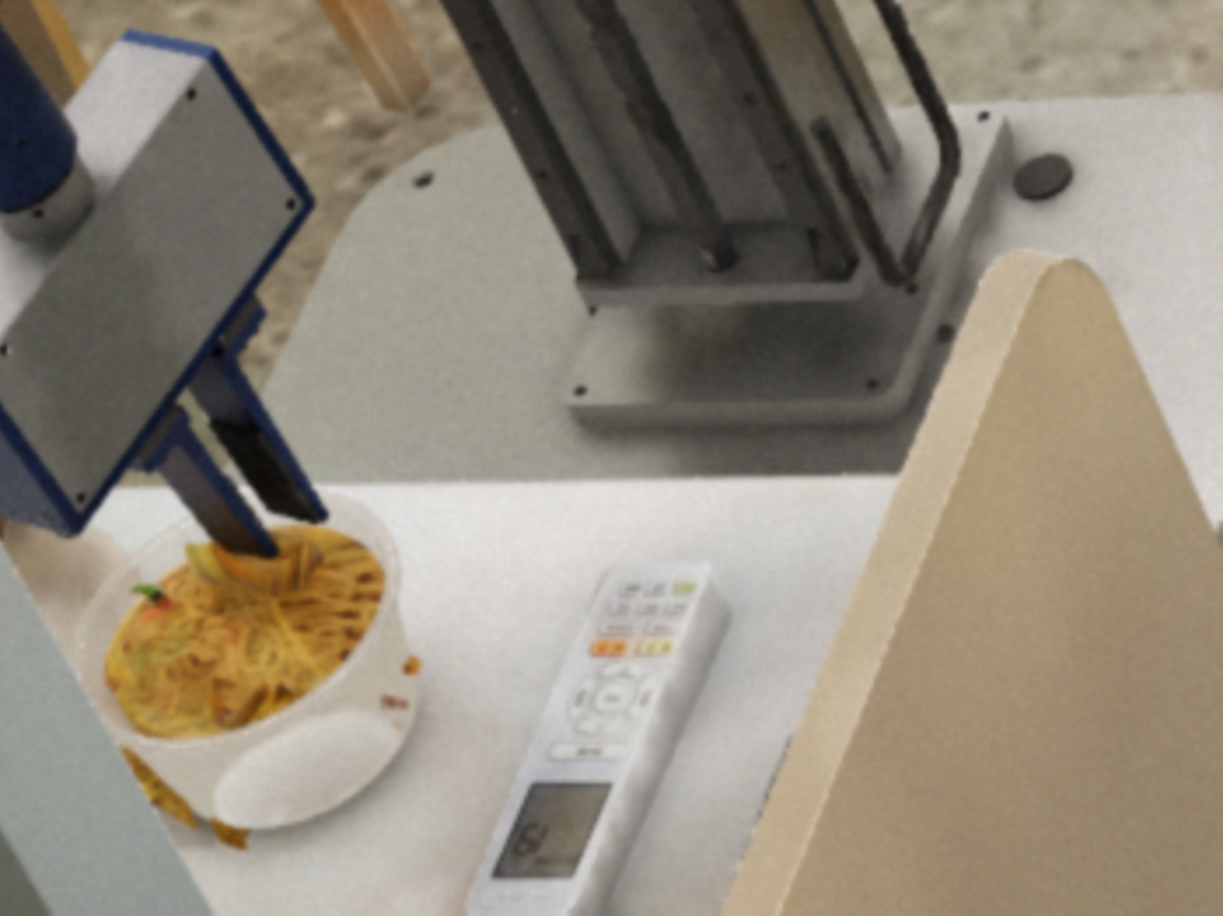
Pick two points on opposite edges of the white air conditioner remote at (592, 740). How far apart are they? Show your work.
Real size: about 4.9 cm
Edges: (541, 719), (665, 772)
Size in pixels = sqrt((665 - 541)^2 + (772 - 719)^2) = 135 px
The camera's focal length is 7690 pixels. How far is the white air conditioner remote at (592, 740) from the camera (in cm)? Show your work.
Depth = focal length * real size / size in pixels = 7690 * 4.9 / 135 = 279.1 cm
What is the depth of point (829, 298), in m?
3.435
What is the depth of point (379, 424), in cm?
357.0
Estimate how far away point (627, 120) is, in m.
3.464
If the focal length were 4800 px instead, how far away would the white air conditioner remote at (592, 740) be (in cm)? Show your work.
Depth = focal length * real size / size in pixels = 4800 * 4.9 / 135 = 174.2 cm
